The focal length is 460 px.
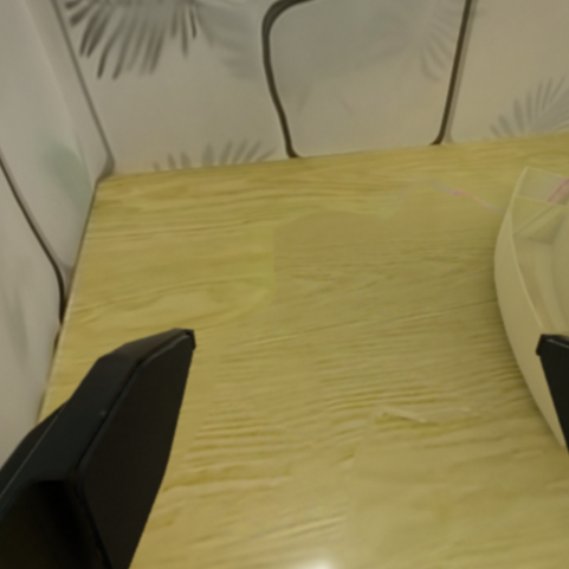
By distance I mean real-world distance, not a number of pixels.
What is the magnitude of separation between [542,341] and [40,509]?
0.10m

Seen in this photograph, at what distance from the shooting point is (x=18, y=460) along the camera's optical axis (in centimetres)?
7.0

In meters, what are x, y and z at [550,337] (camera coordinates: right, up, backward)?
(0.062, -0.013, -0.101)

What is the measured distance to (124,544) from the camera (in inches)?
2.92

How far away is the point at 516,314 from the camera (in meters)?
0.32

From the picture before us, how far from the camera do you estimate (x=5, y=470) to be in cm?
6.9

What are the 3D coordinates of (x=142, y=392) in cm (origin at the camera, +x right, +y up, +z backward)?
(-2.5, -1.9, -8.1)

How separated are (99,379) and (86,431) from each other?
1.2 centimetres

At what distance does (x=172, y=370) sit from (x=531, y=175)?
440 mm

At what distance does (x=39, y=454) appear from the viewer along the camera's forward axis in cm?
6.3

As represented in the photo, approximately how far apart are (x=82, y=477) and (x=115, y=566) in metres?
0.02

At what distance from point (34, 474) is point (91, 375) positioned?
0.02 metres

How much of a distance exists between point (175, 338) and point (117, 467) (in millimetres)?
35

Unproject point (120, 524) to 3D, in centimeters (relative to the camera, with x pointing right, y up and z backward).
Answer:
(-2.6, -3.8, -7.2)

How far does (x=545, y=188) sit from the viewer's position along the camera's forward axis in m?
0.43

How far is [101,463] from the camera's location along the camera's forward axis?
0.07 m

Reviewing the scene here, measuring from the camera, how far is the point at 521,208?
396 millimetres

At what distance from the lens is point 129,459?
7.6 cm
